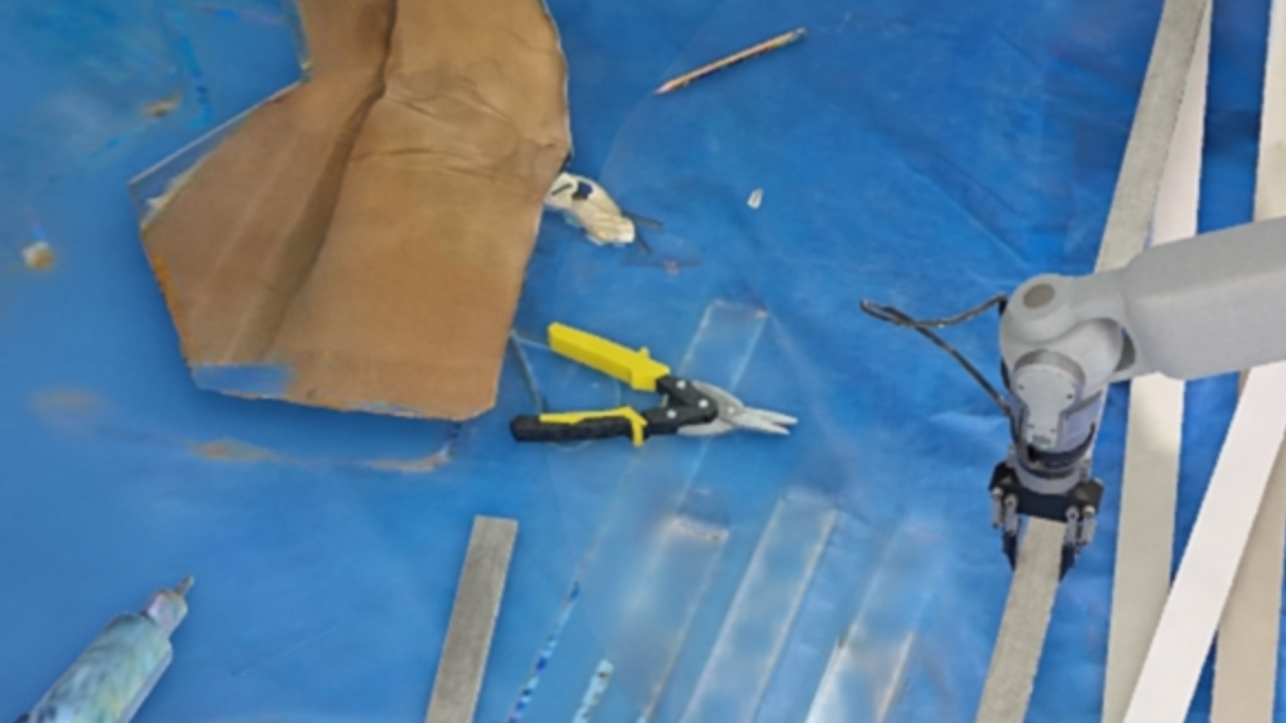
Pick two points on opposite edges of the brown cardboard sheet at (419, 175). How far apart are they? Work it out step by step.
True span: about 36.0 cm
Endpoints: (176, 152), (551, 188)
Apparent span = sqrt((551 - 176)^2 + (188 - 152)^2) = 377 px
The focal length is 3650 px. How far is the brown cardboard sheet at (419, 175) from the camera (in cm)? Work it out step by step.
Distance from the camera = focal length * true span / apparent span = 3650 * 36.0 / 377 = 348.5 cm
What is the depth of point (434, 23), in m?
3.54
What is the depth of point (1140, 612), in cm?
314.0
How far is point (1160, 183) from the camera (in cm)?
341.8
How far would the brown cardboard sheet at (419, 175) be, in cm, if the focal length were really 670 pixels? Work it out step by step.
Distance from the camera = focal length * true span / apparent span = 670 * 36.0 / 377 = 64.0 cm
